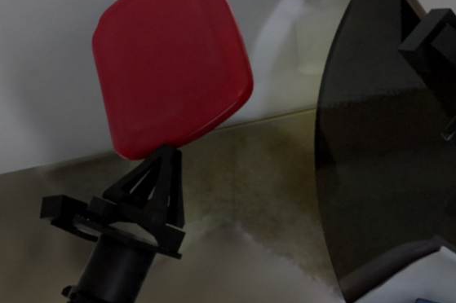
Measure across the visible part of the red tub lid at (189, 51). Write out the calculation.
Physical span ≈ 17.5 cm
Endpoints: (98, 80), (241, 35)
Span in pixels = √((241 - 98)² + (80 - 35)²) = 150 px
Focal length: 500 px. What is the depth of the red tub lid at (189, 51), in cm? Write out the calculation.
Depth = focal length × physical span / span in pixels = 500 × 17.5 / 150 = 58.3 cm
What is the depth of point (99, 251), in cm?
46.0
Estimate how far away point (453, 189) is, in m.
0.587
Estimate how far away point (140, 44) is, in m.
0.573
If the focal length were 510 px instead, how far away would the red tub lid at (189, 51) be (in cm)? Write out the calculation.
Depth = focal length × physical span / span in pixels = 510 × 17.5 / 150 = 59.5 cm
